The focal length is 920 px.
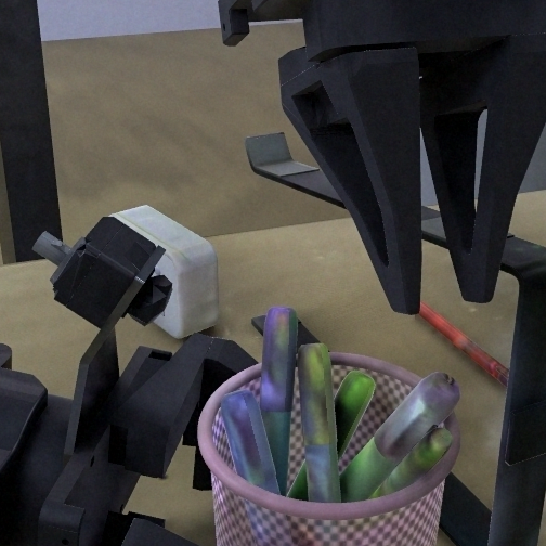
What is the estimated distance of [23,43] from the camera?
2.615ft

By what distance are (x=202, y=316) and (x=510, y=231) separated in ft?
0.886

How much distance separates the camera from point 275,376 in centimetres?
33.7

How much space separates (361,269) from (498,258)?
369 millimetres

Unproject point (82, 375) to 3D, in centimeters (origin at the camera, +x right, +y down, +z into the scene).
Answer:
(-6.3, 3.4, 31.0)

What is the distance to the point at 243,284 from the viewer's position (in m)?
0.617

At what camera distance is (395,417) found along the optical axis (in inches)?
12.63

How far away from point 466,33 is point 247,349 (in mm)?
332

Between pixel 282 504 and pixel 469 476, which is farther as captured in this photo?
pixel 469 476

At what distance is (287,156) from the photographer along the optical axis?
527 mm

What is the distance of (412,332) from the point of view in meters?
0.561

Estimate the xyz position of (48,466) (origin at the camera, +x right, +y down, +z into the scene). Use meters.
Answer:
(-0.077, 0.066, 0.324)

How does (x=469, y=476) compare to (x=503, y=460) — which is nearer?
(x=503, y=460)

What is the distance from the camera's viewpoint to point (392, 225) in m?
0.255

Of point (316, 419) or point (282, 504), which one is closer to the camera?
point (282, 504)

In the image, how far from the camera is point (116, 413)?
33.3 cm

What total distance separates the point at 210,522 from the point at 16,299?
247mm
